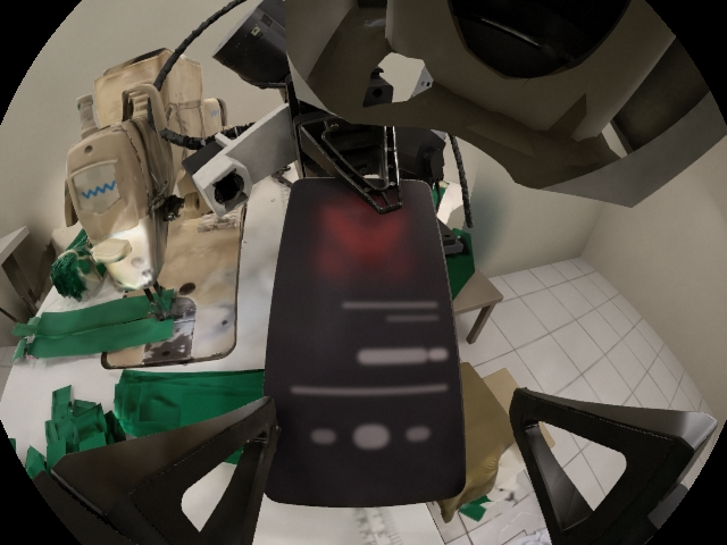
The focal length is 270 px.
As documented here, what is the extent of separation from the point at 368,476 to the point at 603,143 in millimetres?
111

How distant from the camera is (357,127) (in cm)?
15.8

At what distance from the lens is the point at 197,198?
0.231 m

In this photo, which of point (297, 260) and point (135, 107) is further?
point (135, 107)

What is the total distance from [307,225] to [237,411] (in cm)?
9.2

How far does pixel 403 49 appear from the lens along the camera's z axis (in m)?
0.015

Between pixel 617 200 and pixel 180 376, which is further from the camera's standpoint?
pixel 180 376

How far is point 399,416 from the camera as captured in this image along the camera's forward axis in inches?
3.65

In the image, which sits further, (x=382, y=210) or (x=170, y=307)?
(x=170, y=307)

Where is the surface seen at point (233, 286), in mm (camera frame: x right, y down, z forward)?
(-163, 18, 312)

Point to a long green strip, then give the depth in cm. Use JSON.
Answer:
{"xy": [99, 320], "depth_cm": 22.8}

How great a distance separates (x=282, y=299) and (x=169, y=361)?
0.212m

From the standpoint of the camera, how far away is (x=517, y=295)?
4.767 ft

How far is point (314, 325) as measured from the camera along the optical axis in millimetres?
108

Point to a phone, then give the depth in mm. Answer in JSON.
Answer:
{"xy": [389, 313], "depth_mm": 112}

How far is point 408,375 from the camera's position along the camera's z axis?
0.100 meters

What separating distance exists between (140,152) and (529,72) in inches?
9.76

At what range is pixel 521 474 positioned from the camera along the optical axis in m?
0.676

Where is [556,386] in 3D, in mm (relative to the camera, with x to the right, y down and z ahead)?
(903, 535, 962)
